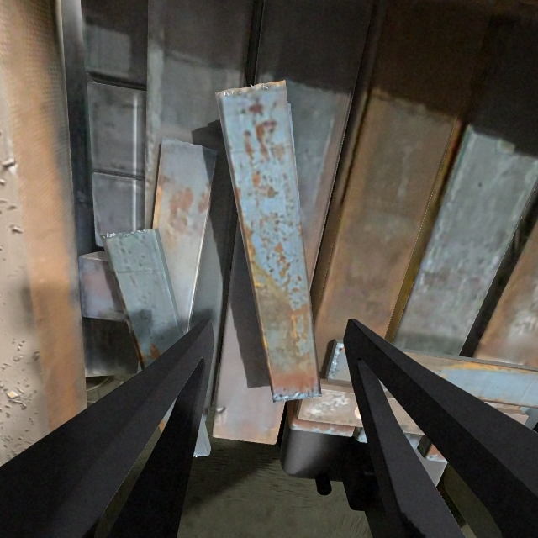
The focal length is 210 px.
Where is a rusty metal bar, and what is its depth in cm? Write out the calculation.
Pixel: (271, 255)
Opposite edges: (249, 84), (288, 400)
Apparent size = √((288 - 249)² + (400 - 84)²) = 318 px
Actual size ≈ 23.0 cm
Distance from the camera = focal length · actual size / apparent size = 210 · 23.0 / 318 = 15.2 cm
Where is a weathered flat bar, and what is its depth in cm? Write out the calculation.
Pixel: (140, 253)
Opposite edges: (121, 302), (172, 286)
Apparent size = √((172 - 121)² + (302 - 286)²) = 53 px
Actual size ≈ 4.4 cm
Distance from the camera = focal length · actual size / apparent size = 210 · 4.4 / 53 = 17.4 cm
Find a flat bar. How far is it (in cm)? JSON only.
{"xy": [173, 218], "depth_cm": 16.6}
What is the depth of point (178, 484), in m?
0.060
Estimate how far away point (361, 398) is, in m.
0.076
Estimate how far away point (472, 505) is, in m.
0.734
